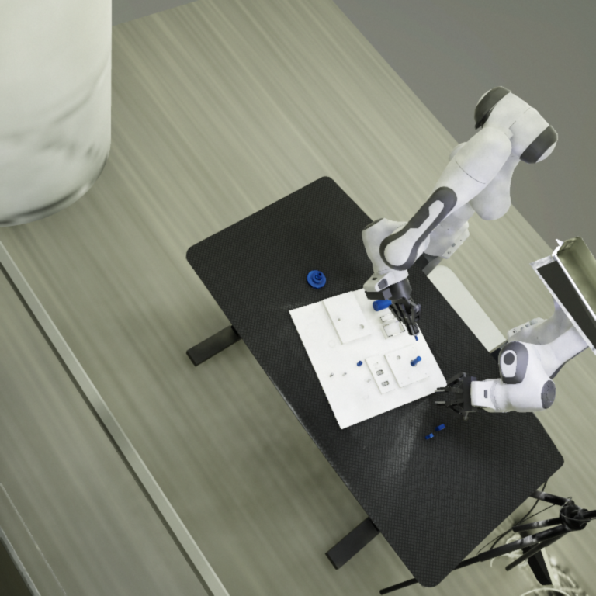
Measure how much further back the surface at (262, 558) is relative to the surface at (424, 520). [meters] Answer in JSON.
=> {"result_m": 0.56}
Measure how much further back the surface at (393, 179) is relative to the surface at (520, 154). [meters] Answer in JSON.
=> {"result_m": 1.69}
Measure how much further back the surface at (72, 391) is relative to the surface at (268, 296). [meters] Answer in JSON.
=> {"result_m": 0.47}
